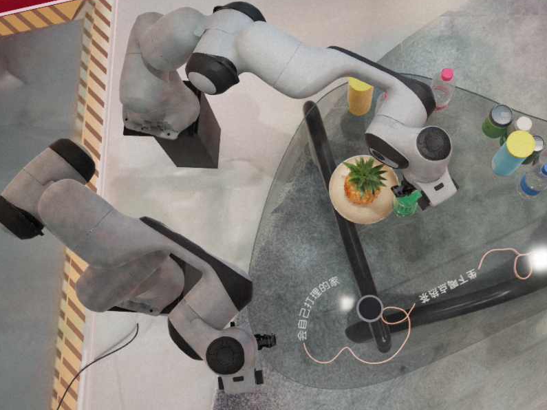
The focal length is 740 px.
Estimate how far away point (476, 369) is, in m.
2.294
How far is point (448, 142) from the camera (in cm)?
145.3
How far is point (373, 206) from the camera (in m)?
2.038
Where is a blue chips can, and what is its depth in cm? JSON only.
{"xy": [518, 140], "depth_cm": 186.1}
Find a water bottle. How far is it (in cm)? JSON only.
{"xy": [442, 91], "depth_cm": 193.9}
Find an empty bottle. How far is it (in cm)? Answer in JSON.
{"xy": [546, 175], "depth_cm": 182.7}
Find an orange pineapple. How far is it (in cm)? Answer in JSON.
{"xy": [363, 190], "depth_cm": 189.6}
